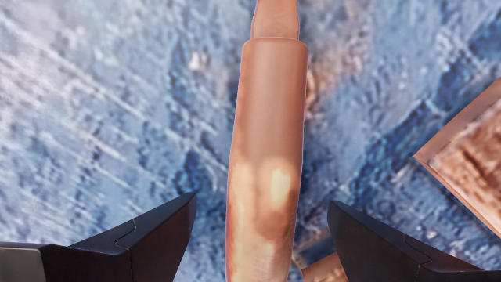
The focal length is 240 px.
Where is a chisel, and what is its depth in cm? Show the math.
Pixel: (273, 173)
Endpoints: (232, 138), (302, 144)
Span in the image = sqrt((302 - 232)**2 + (144 - 138)**2) = 70 px
Actual span ~ 2.9 cm
Distance from the camera = focal length * actual span / span in the image = 240 * 2.9 / 70 = 9.9 cm
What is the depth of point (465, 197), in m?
0.12
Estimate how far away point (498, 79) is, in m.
0.11
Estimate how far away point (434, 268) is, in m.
0.06
